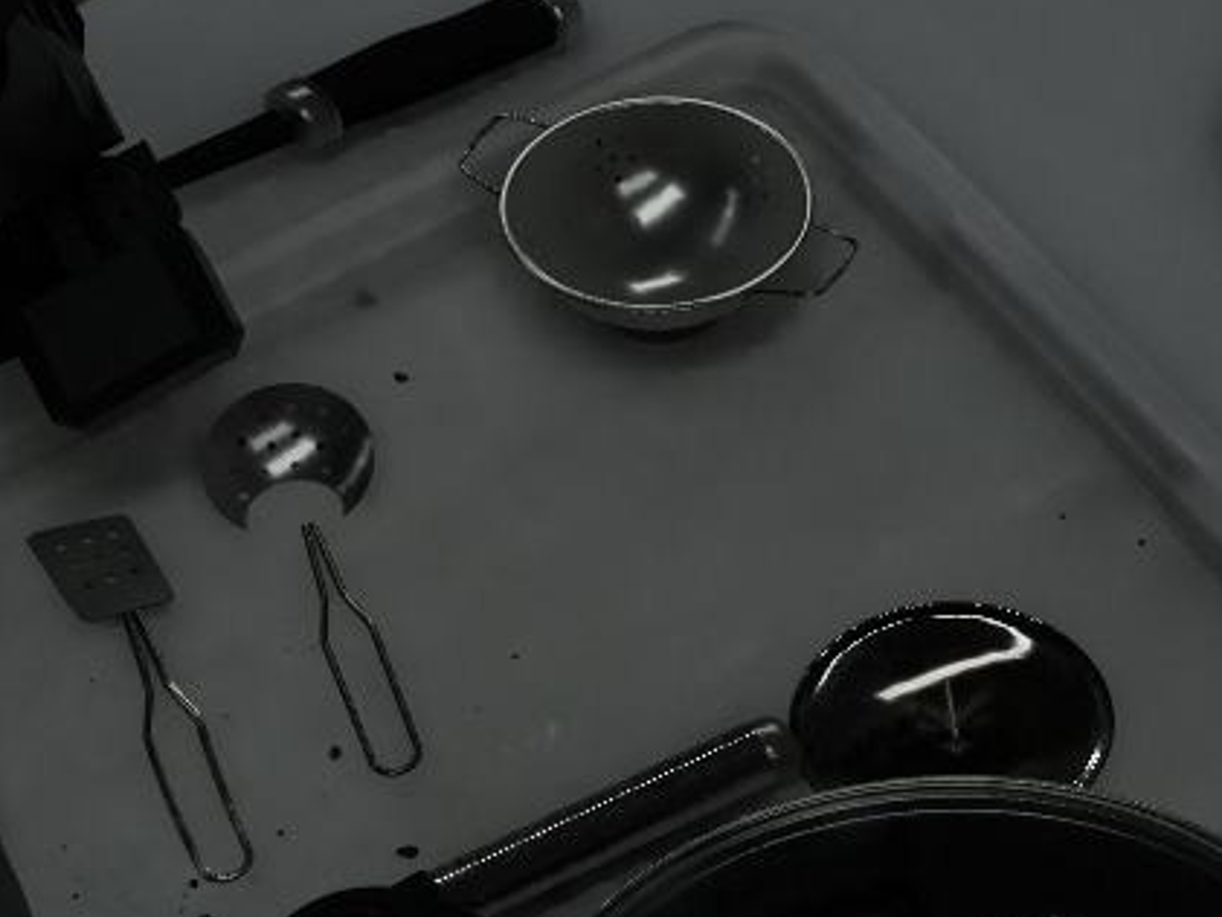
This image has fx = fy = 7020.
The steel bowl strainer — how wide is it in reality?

It's about 0.10 m across.

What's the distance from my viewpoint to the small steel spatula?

Roughly 2.11 m.

